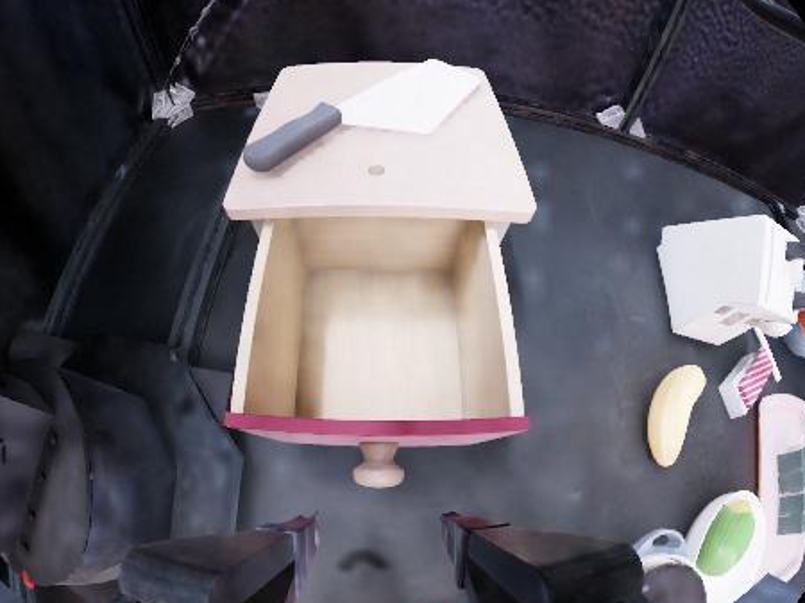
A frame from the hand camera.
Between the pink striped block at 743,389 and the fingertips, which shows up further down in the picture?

The fingertips

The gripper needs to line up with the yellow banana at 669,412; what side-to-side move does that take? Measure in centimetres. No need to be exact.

Right 20 cm

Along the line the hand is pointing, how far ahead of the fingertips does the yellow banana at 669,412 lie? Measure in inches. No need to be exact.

~3 in

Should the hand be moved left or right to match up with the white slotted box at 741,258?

Right

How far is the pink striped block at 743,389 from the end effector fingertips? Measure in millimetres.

~328 mm

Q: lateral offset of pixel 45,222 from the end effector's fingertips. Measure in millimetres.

Left 322 mm

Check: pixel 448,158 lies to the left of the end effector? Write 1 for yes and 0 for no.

0

